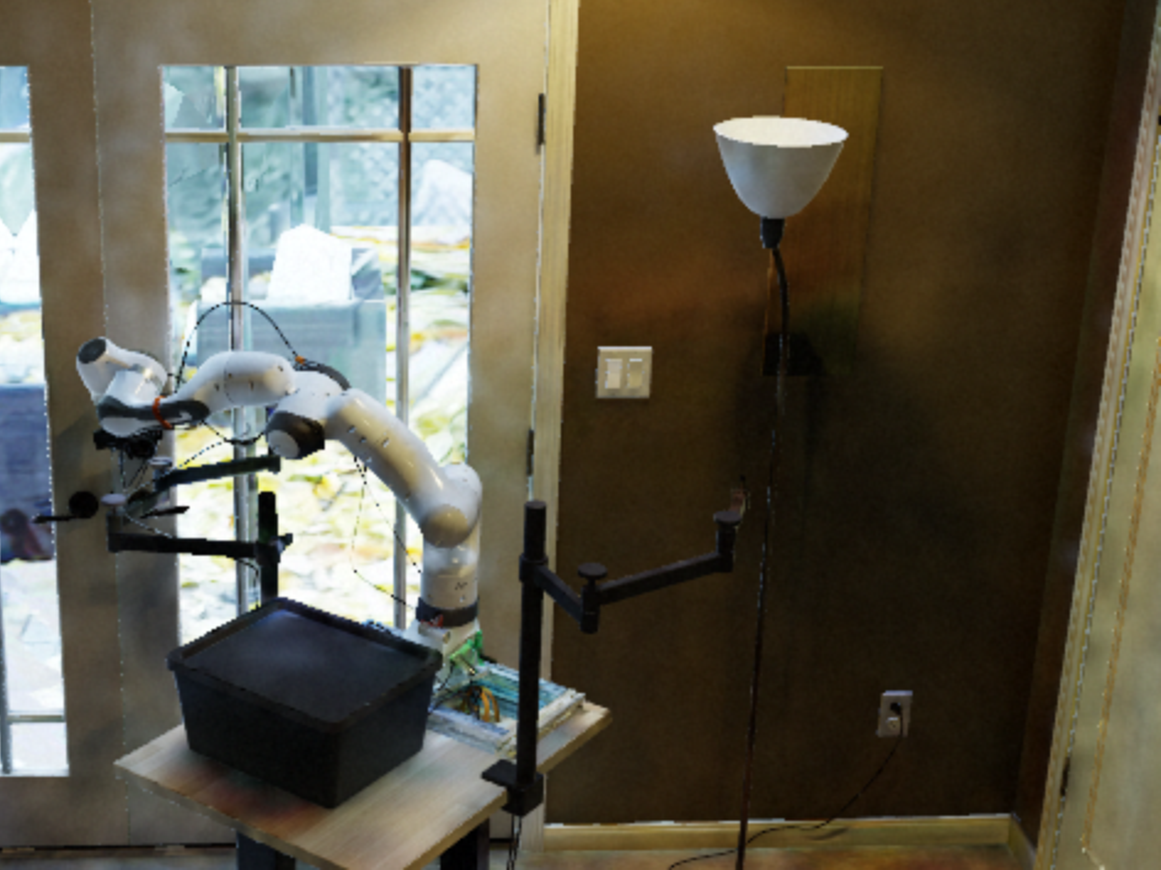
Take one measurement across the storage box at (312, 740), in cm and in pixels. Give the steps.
Physical span ≈ 43.2 cm
Edges: (187, 739), (423, 741)
Span in the image = sqrt((423 - 187)^2 + (741 - 739)^2) = 236 px
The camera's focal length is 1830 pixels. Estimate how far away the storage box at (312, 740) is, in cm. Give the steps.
Depth = focal length * physical span / span in the image = 1830 * 43.2 / 236 = 335.0 cm
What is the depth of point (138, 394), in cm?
364.4
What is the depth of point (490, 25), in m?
3.703
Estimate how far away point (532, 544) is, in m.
3.117
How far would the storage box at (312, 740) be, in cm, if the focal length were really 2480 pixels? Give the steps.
Depth = focal length * physical span / span in the image = 2480 * 43.2 / 236 = 454.0 cm
